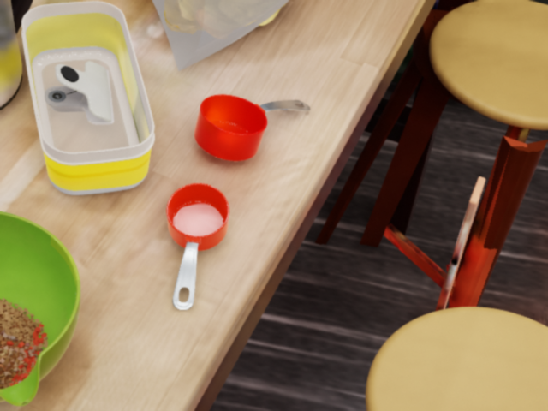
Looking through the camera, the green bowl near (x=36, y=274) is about 3.7 feet away.
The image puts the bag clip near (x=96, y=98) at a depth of 4.3 feet.
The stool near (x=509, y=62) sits 6.5 feet from the camera.
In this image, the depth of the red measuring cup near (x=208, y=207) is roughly 4.1 feet.
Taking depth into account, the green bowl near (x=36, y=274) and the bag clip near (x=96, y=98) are 0.8 feet apart.
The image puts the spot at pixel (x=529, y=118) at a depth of 6.2 feet.
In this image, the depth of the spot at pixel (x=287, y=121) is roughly 4.5 feet.
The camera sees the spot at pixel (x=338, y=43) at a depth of 4.8 feet.
